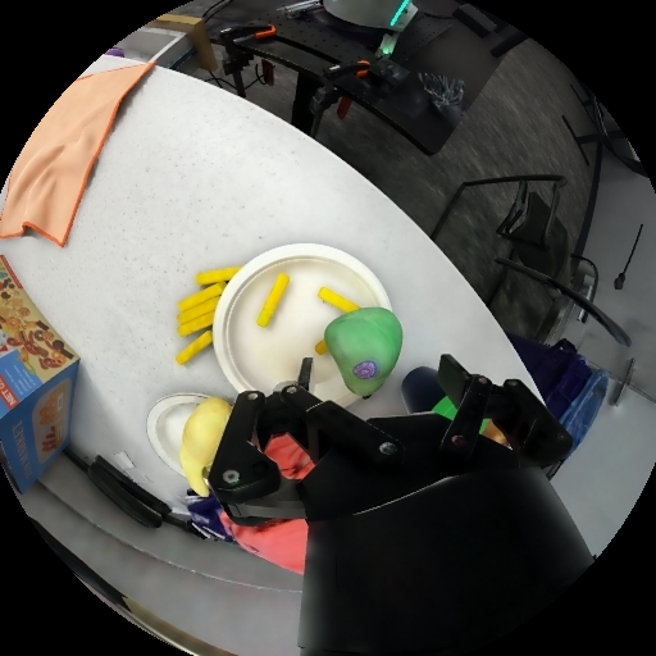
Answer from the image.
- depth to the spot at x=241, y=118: 17.0 cm.
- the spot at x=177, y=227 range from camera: 19.3 cm.
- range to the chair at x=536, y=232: 72.8 cm.
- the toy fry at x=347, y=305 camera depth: 23.1 cm.
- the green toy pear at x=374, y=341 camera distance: 18.5 cm.
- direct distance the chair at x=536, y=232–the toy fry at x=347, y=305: 108.7 cm.
